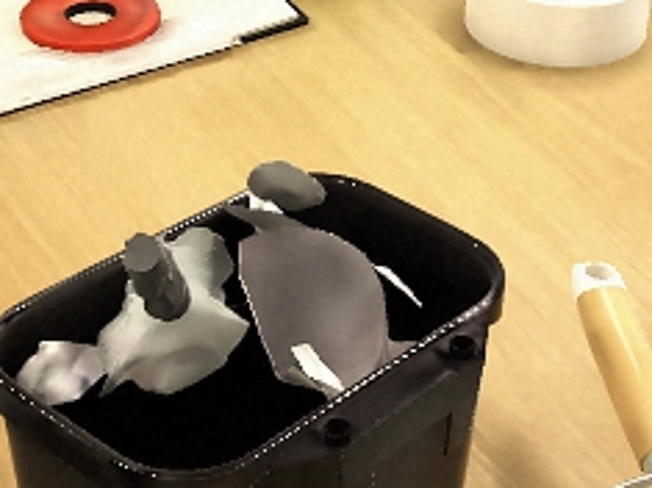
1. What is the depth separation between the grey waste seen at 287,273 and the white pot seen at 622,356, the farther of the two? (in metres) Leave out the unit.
0.095
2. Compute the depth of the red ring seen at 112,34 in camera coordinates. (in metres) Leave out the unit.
1.129
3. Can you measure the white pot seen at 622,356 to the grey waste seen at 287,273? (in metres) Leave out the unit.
0.181
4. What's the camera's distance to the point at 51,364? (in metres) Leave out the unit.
0.585
